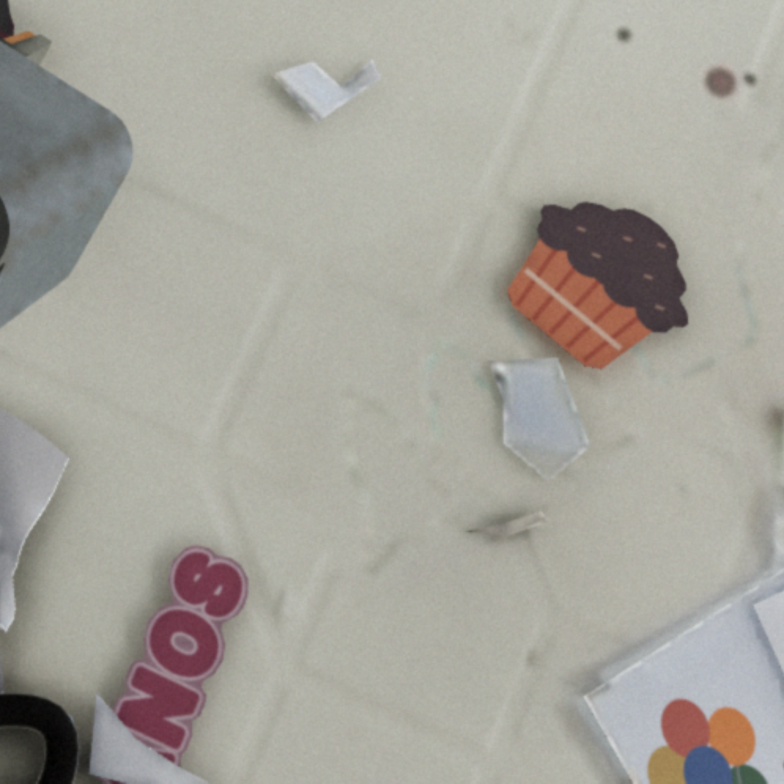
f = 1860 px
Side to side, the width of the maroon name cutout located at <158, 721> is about 0.8 inches.
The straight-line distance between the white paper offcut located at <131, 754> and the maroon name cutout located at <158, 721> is 0.4 inches.
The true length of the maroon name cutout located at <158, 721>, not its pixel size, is 2.0 inches.
